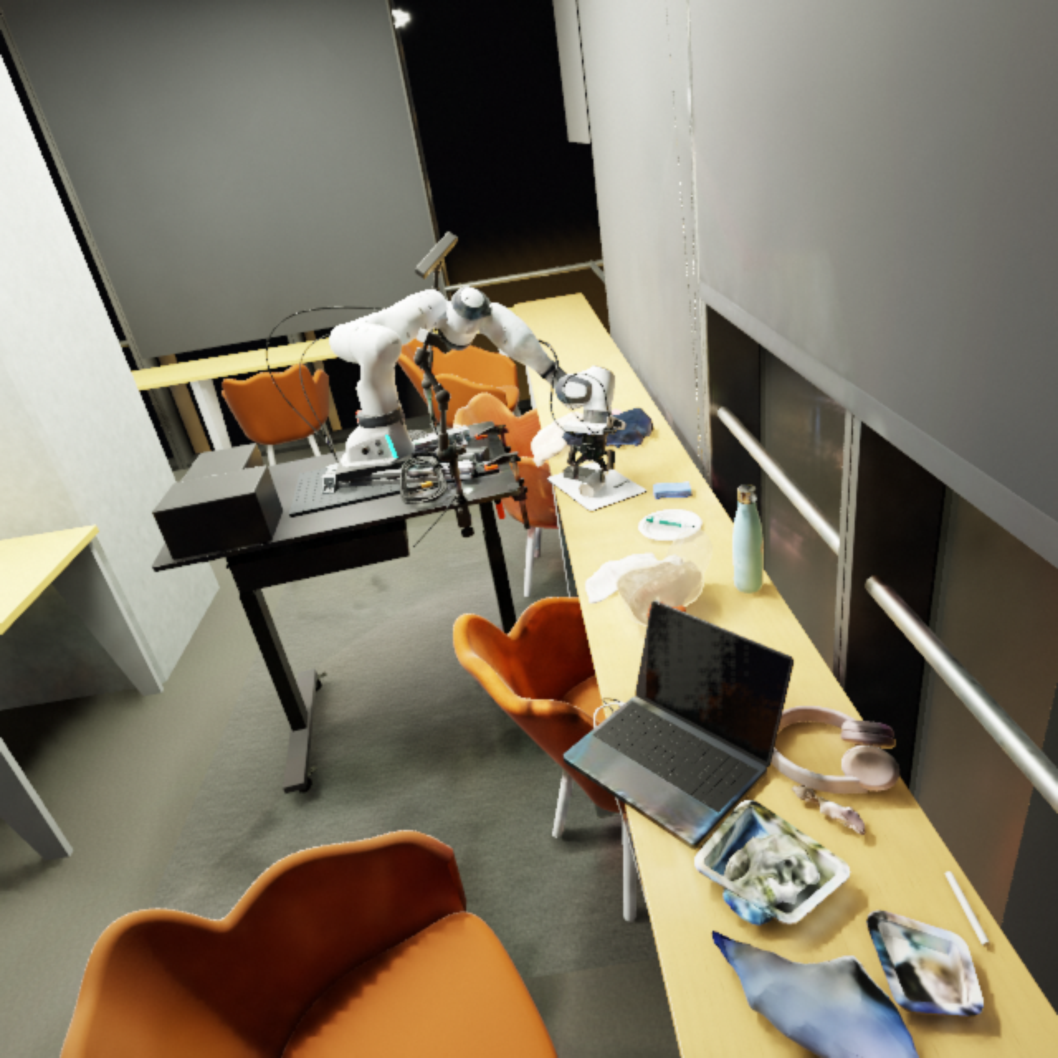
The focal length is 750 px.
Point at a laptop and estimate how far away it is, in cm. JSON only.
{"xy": [663, 741], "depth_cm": 138.6}
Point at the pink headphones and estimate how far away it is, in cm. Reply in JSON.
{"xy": [860, 776], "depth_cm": 122.3}
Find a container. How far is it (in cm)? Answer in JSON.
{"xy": [744, 819], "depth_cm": 120.6}
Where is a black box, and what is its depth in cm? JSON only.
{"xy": [214, 528], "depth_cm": 199.2}
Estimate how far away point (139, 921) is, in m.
1.18
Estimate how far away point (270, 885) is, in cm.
133.4
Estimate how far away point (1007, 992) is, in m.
0.95
